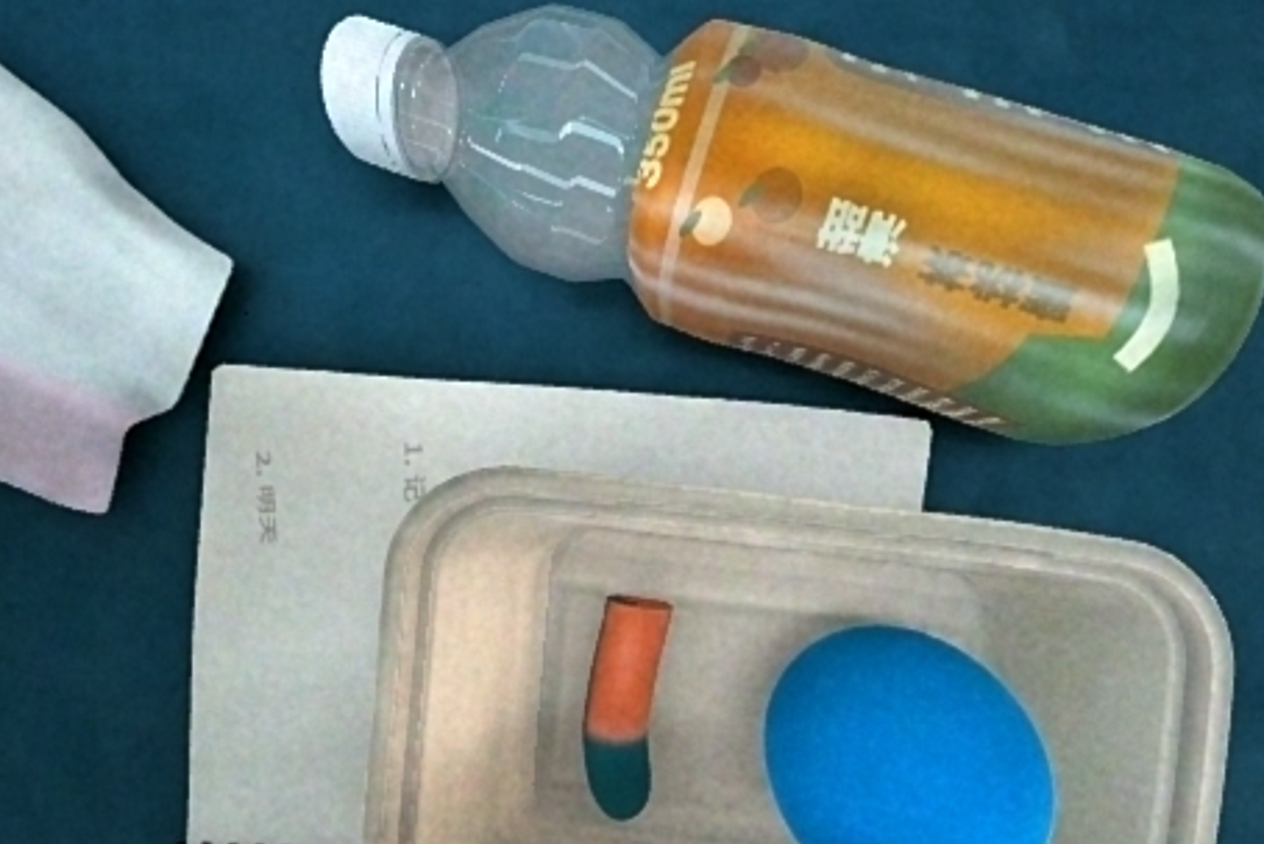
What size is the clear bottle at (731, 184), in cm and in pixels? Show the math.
Real span ≈ 18.6 cm
Opposite edges: (398, 84), (1244, 339)
Apparent span = √((1244 - 398)² + (339 - 84)²) = 884 px
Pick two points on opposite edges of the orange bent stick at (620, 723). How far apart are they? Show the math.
Real span ≈ 6.0 cm
Opposite edges: (609, 815), (636, 596)
Apparent span = √((636 - 609)² + (815 - 596)²) = 221 px
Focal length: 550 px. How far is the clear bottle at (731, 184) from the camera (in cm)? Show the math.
Distance = focal length × real span / apparent span = 550 × 18.6 / 884 = 11.6 cm
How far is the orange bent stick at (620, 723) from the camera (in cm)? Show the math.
Distance = focal length × real span / apparent span = 550 × 6.0 / 221 = 14.9 cm
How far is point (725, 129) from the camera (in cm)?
10.9
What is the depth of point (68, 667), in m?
0.172
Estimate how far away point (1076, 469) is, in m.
0.170
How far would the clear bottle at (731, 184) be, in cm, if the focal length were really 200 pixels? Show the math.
Distance = focal length × real span / apparent span = 200 × 18.6 / 884 = 4.2 cm
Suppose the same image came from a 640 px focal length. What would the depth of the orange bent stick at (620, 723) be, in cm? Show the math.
Distance = focal length × real span / apparent span = 640 × 6.0 / 221 = 17.4 cm
